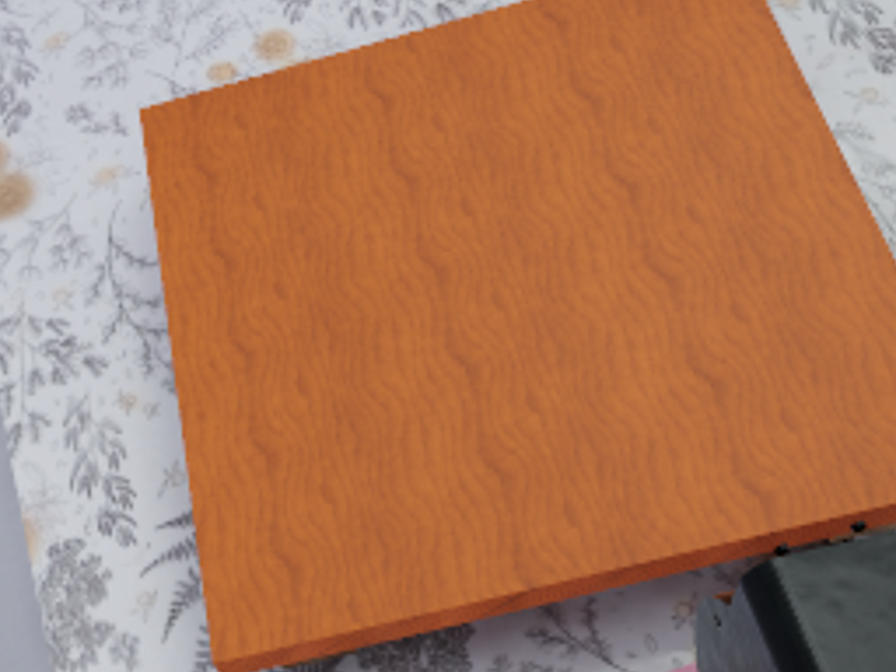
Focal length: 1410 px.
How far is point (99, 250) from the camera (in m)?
0.888
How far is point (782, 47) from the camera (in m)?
0.755
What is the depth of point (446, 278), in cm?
72.8
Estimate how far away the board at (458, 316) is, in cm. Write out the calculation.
Real size ≈ 35.6 cm
Opposite edges: (175, 383), (874, 220)
Size in pixels = √((874 - 175)² + (383 - 220)²) = 718 px
Depth = focal length · real size / size in pixels = 1410 · 35.6 / 718 = 69.9 cm
